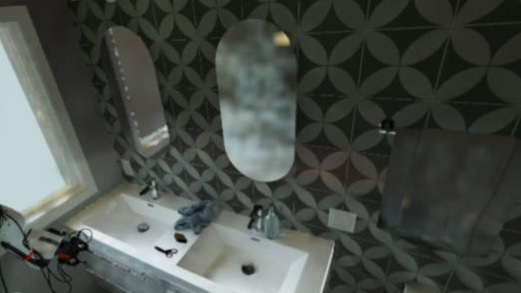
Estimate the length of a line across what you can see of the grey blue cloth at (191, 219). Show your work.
Actual span ≈ 23.5 cm
Edges: (174, 225), (214, 213)
Span in the image = √((214 − 174)² + (225 − 213)²) = 42 px
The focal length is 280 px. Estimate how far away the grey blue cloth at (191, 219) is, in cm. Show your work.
Distance = focal length × actual span / span in the image = 280 × 23.5 / 42 = 156.7 cm
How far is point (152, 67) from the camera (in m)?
1.410
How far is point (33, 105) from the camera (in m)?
1.536
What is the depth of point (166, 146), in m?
1.632
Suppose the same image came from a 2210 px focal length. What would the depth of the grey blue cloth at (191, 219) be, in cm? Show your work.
Distance = focal length × actual span / span in the image = 2210 × 23.5 / 42 = 1236.5 cm
